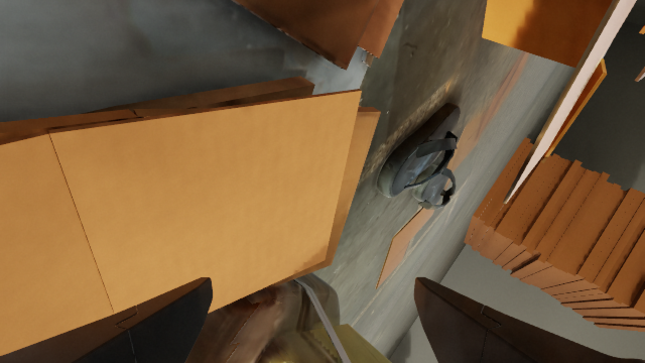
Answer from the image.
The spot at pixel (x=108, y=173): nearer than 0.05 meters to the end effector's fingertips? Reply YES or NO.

NO.

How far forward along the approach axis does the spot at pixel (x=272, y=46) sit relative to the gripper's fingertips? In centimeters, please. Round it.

~13 centimeters.

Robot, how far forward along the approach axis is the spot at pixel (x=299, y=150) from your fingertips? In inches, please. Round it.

~3 inches.

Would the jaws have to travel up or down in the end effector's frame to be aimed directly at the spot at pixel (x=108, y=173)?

Up.

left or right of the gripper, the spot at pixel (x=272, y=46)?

Left.

